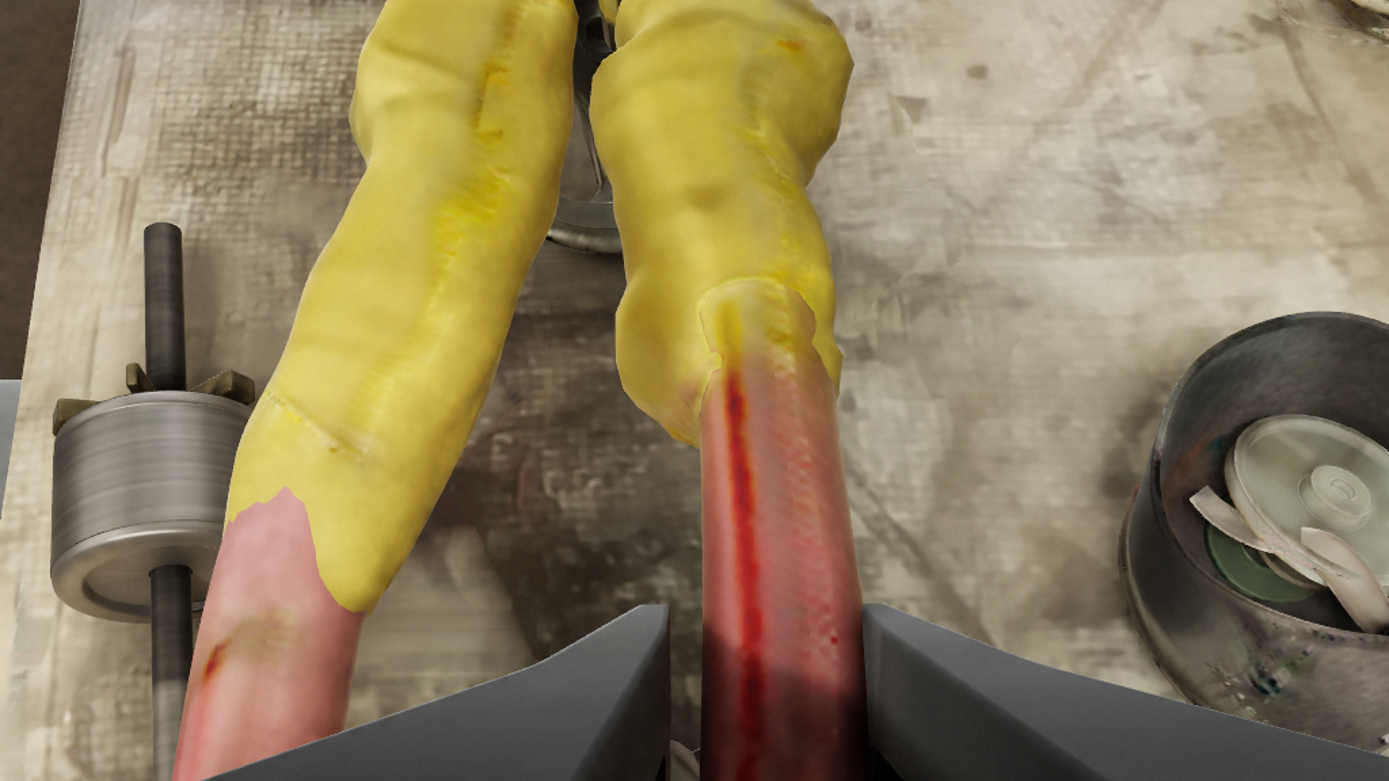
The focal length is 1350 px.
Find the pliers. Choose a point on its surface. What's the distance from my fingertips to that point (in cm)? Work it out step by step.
Where the fingertips would meet: at (760, 670), depth ≈ 12.0 cm
Pliers: at (442, 267), depth ≈ 13.6 cm
Ahead = object depth - fingertip depth = 13.6 - 12.0 = 1.6 cm
Right of the fingertips ≈ -3.1 cm
Down from the fingertips ≈ -3.7 cm
Straight-line distance = sqrt(ahead^2 + right^2 + down^2) = sqrt(1.6^2 + (-3.1)^2 + (-3.7)^2) = 5.1 cm
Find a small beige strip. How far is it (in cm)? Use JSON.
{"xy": [1367, 613], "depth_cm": 26.0}
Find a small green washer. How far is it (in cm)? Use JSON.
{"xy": [1266, 587], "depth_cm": 27.9}
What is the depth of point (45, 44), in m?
1.109
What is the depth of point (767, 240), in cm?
12.6
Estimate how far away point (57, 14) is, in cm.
112.6
